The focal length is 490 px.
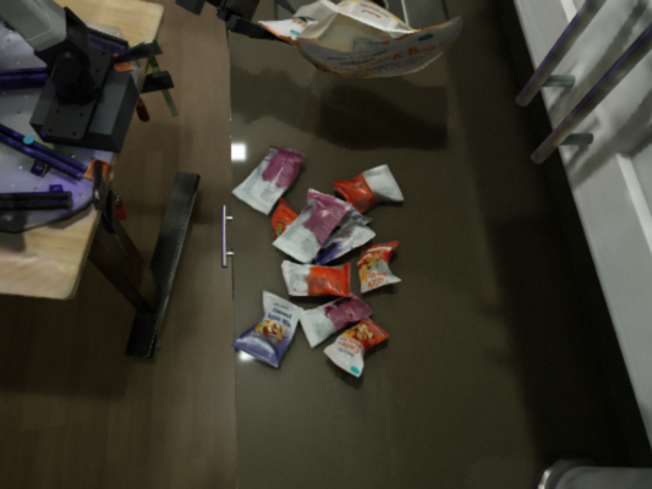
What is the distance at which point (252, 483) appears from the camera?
0.686 m

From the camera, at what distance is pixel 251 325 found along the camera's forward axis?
0.770m

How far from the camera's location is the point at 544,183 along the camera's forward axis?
93.1cm

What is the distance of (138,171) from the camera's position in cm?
186.4

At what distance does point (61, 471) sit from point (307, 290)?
1.198 metres

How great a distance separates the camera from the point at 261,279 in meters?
0.800

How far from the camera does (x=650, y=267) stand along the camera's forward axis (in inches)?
12.65

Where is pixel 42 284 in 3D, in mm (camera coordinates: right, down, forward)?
(-476, 67, 821)

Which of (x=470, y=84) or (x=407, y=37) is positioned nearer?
(x=407, y=37)

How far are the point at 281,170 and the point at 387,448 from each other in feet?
1.573

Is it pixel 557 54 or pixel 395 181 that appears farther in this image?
pixel 395 181

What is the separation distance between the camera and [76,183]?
88.6 cm

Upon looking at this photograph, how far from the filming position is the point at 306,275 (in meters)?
0.770

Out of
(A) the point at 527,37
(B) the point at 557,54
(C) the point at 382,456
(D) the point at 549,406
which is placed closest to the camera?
(B) the point at 557,54

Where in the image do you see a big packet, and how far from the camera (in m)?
(317, 39), 0.903 m

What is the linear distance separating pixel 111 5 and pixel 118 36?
97mm

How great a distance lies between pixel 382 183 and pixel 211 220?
3.618 feet

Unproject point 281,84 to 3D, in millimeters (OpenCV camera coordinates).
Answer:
(-86, -314, 955)
